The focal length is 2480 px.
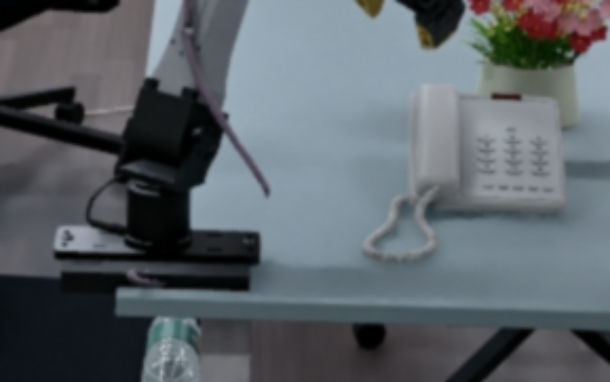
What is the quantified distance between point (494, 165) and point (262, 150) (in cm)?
28.5

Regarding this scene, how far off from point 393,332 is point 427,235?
1.73 metres

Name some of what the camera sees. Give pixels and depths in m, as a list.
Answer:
- artificial flowers (549, 74): 2.855 m
- white coiled phone cord (366, 247): 2.464 m

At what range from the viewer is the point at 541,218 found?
2.59 m

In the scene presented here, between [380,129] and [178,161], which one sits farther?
[380,129]

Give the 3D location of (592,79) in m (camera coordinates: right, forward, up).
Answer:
(0.357, 3.096, 0.139)

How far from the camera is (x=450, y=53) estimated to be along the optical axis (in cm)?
318.1

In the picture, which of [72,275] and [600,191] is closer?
[72,275]

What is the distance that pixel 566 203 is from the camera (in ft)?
8.67

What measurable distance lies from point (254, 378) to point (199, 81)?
5.621ft

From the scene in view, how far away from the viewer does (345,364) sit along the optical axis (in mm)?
4089

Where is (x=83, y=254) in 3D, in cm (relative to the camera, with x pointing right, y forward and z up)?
(-21.3, 237.8, -6.1)

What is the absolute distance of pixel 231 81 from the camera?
302.5cm

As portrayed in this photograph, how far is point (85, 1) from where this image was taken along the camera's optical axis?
4.68 metres

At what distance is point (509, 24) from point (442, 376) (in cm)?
131.9

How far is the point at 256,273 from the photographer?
2.41 m

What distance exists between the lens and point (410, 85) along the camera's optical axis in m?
3.04
